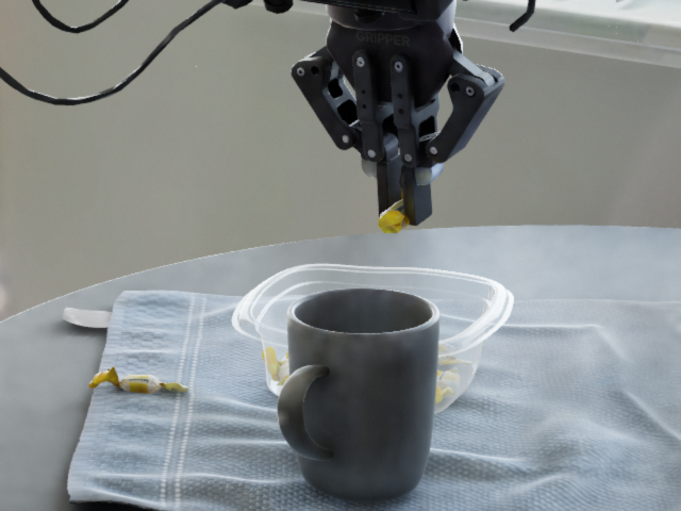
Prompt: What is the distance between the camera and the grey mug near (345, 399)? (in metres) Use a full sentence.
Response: From the lens, the grey mug near (345, 399) is about 1.24m away.

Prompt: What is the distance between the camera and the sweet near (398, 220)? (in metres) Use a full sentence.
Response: From the lens, the sweet near (398, 220) is about 1.27m away.

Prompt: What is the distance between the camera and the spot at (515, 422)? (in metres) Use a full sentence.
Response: From the lens, the spot at (515, 422) is about 1.40m away.

